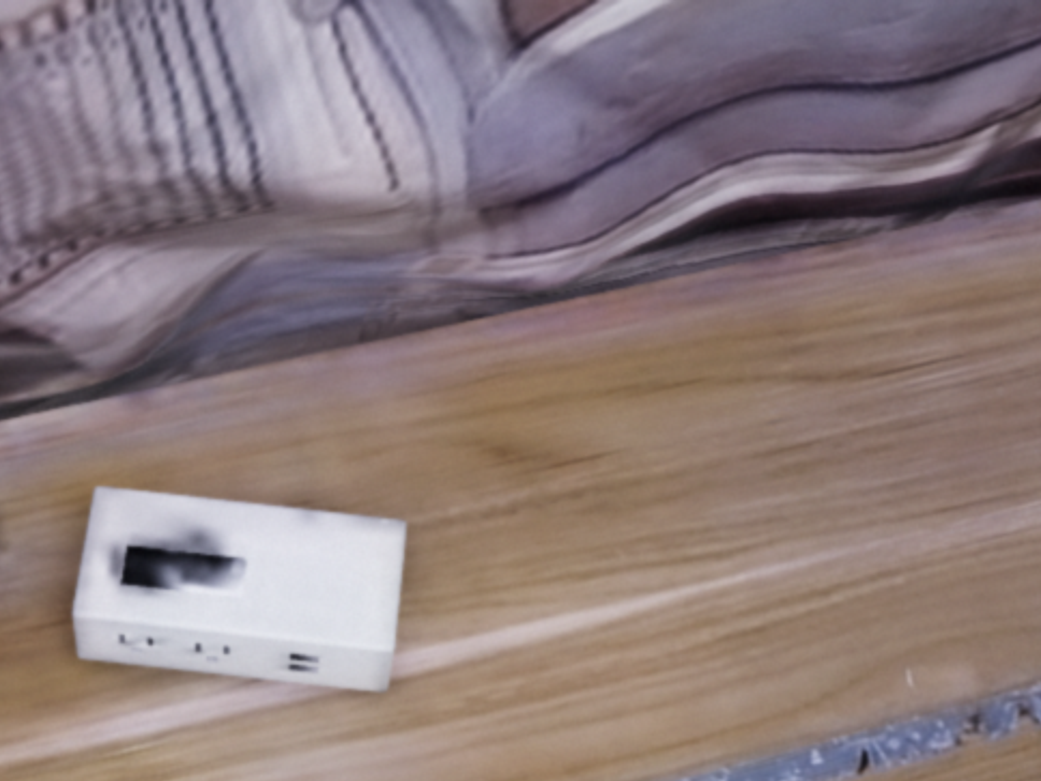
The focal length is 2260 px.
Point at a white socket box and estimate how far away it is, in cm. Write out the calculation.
Pixel: (257, 577)
Opposite edges: (79, 571), (397, 606)
Span in pixels = sqrt((397 - 79)**2 + (606 - 571)**2) = 320 px
True span ~ 14.1 cm
Distance = focal length * true span / span in pixels = 2260 * 14.1 / 320 = 99.6 cm
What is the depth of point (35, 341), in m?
1.010
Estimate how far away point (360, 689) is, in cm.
102.5
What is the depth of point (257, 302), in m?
1.146
